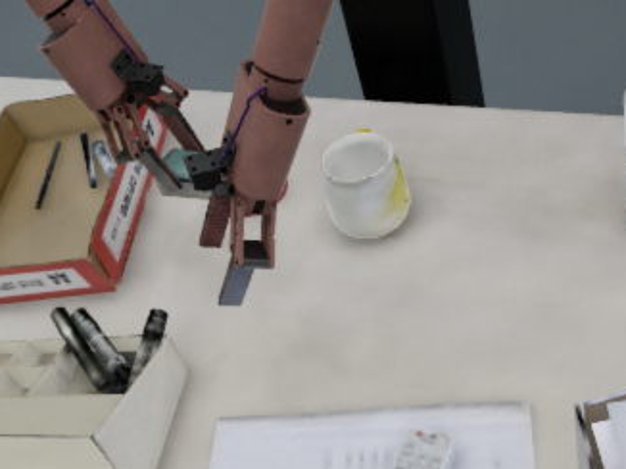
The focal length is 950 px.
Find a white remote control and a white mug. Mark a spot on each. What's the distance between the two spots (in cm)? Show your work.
White remote control: pixel (411, 468), depth ≈ 81.1 cm
White mug: pixel (365, 197), depth ≈ 101.6 cm
Offset across the image ≈ 23.6 cm
Depth offset = 101.6 − 81.1 = 20.5 cm
Distance = √(offset across the image² + depth offset²) = √(23.6² + 20.5²) = 31.3 cm
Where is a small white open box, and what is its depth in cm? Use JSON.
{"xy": [0, 402], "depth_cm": 90.1}
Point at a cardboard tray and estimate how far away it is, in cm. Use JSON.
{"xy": [16, 248], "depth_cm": 121.1}
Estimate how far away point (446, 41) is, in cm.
132.0
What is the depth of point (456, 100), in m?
1.383
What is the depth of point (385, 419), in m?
0.879
